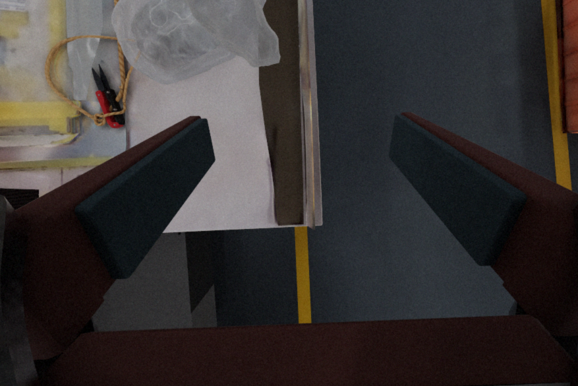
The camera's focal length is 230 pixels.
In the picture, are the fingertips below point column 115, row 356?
no
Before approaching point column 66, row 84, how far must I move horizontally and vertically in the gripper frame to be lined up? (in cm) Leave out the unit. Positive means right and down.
(-34.4, 1.4)
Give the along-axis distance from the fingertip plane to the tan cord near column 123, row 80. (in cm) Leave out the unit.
26.6
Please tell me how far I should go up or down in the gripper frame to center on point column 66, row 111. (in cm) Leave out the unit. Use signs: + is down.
4.9
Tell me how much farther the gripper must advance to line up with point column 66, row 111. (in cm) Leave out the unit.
24.1
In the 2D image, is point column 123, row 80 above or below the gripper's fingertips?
above
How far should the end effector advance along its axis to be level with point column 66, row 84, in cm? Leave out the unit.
26.0
